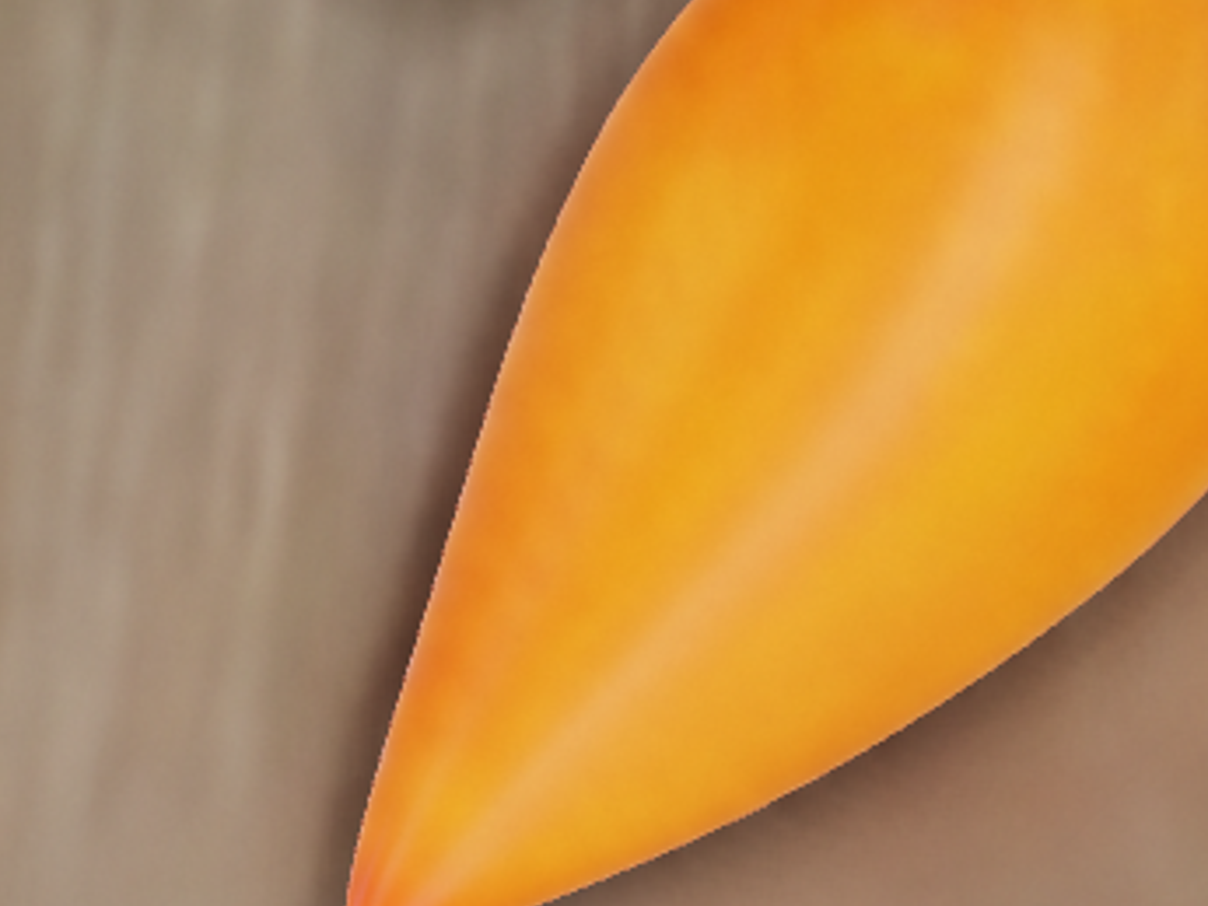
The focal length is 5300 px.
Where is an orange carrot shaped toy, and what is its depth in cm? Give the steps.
Pixel: (999, 110)
Edges: (557, 218), (1000, 662)
Apparent size = sqrt((1000 - 557)^2 + (662 - 218)^2) = 627 px
Real size: about 3.4 cm
Depth = focal length * real size / apparent size = 5300 * 3.4 / 627 = 28.7 cm
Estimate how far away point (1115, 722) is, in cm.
28.8
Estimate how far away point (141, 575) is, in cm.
30.0
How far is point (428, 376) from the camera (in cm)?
30.7
